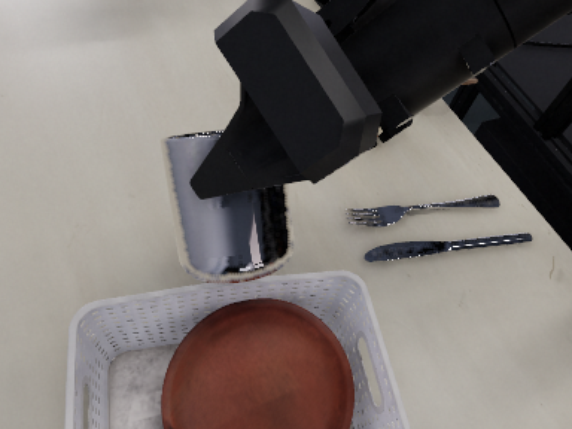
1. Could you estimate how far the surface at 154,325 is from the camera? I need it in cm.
38.7 cm
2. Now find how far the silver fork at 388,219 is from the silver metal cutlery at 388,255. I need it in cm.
4.6 cm
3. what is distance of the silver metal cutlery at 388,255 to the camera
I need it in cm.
50.3 cm
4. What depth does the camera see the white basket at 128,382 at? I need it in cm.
40.1 cm
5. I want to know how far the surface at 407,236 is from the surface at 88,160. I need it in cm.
35.0 cm
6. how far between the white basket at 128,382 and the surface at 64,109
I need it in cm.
31.9 cm
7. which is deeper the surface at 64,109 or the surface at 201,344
the surface at 64,109
